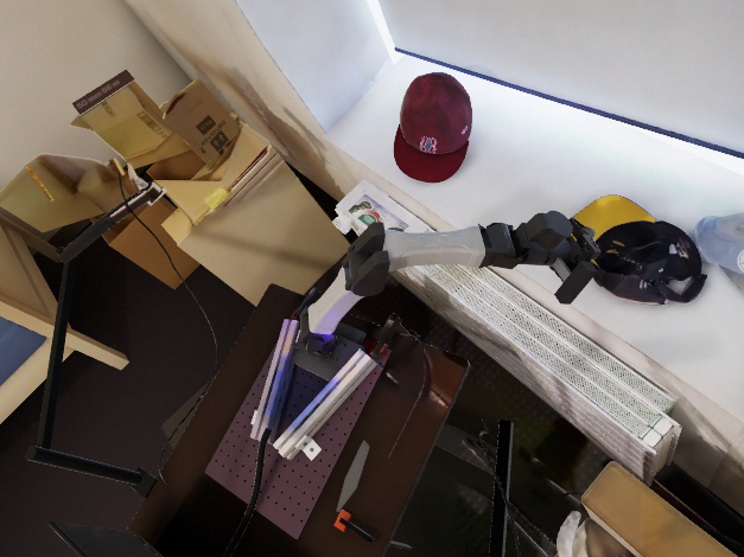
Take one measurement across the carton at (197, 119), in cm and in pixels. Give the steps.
Physical size: about 16.3 cm
Opposite edges: (181, 136), (217, 100)
Size in pixels = sqrt((217 - 181)^2 + (136 - 100)^2) = 51 px
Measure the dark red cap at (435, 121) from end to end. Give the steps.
Physical size: about 28.2 cm
Opposite edges: (423, 182), (445, 72)
Size in pixels = sqrt((445 - 423)^2 + (182 - 72)^2) = 112 px
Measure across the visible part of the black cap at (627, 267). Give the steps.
Physical size: about 18.6 cm
Opposite edges: (612, 295), (656, 219)
Size in pixels = sqrt((656 - 612)^2 + (295 - 219)^2) = 88 px
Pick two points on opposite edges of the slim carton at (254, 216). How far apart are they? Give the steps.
Physical size: about 46.3 cm
Opposite edges: (197, 261), (300, 181)
Size in pixels = sqrt((300 - 197)^2 + (261 - 181)^2) = 130 px
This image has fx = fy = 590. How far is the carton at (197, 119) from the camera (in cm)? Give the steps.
Distance = focal length * physical size / size in pixels = 590 * 16.3 / 51 = 188.6 cm
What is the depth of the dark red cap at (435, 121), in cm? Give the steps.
Distance = focal length * physical size / size in pixels = 590 * 28.2 / 112 = 148.6 cm
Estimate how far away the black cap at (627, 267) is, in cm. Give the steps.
Distance = focal length * physical size / size in pixels = 590 * 18.6 / 88 = 124.7 cm
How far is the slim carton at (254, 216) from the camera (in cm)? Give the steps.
Distance = focal length * physical size / size in pixels = 590 * 46.3 / 130 = 210.1 cm
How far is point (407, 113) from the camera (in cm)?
143.6
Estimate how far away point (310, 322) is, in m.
1.29
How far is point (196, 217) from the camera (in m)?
1.89
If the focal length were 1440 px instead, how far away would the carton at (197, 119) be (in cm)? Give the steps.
Distance = focal length * physical size / size in pixels = 1440 * 16.3 / 51 = 460.2 cm
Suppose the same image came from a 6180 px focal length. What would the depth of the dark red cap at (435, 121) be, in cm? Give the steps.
Distance = focal length * physical size / size in pixels = 6180 * 28.2 / 112 = 1556.0 cm
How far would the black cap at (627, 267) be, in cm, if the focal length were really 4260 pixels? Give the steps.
Distance = focal length * physical size / size in pixels = 4260 * 18.6 / 88 = 900.4 cm
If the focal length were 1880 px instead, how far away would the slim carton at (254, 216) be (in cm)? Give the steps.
Distance = focal length * physical size / size in pixels = 1880 * 46.3 / 130 = 669.6 cm
